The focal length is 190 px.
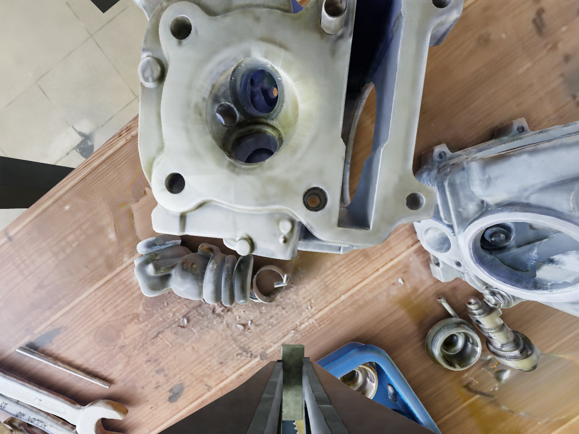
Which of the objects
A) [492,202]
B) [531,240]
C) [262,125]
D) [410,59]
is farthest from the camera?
[531,240]

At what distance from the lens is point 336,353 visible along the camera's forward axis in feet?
0.566

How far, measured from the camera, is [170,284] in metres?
0.137

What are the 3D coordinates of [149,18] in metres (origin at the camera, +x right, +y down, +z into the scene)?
(-0.059, -0.084, 0.080)

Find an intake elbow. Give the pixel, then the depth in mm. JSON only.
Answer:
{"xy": [225, 275], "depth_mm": 138}

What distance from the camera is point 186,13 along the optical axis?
7.5 cm

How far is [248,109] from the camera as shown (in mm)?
89

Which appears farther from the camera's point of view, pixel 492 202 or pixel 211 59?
pixel 492 202

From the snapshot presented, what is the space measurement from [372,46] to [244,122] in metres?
0.075

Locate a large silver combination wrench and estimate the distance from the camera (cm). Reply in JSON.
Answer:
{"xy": [24, 393], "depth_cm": 17.6}

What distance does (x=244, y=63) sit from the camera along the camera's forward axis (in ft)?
0.251

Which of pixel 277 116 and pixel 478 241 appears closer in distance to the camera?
pixel 277 116

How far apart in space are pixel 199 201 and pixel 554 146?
0.170 metres

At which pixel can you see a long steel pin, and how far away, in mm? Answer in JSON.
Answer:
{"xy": [31, 354], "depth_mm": 178}

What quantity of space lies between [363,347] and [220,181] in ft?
0.547

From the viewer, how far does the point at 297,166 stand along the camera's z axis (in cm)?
7.4

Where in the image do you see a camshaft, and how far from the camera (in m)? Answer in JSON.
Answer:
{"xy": [507, 346], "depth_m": 0.164}

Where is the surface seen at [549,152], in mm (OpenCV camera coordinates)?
(129, -32, 94)

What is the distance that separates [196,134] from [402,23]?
86 mm

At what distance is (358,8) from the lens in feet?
0.263

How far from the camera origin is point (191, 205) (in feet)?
0.263

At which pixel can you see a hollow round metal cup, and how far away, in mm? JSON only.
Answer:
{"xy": [460, 348], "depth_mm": 180}
